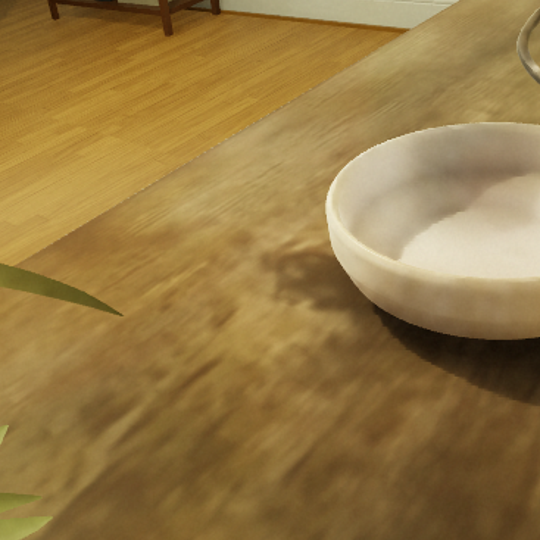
- Range to the small white bowl @ column 475, row 272?
- About 21.6 cm.
- Range to point column 262, row 434?
- About 17.9 cm.
- Range to point column 459, row 149?
- About 24.5 cm.
- Range to point column 124, row 446?
- About 18.0 cm.
- Range to point column 64, row 524?
- About 16.2 cm.
- Range to point column 228, row 453?
- About 17.5 cm.
- distance camera point column 6, row 378
- About 20.5 cm.
- What's the range from the camera to point column 15, row 315?
- About 23.0 cm.
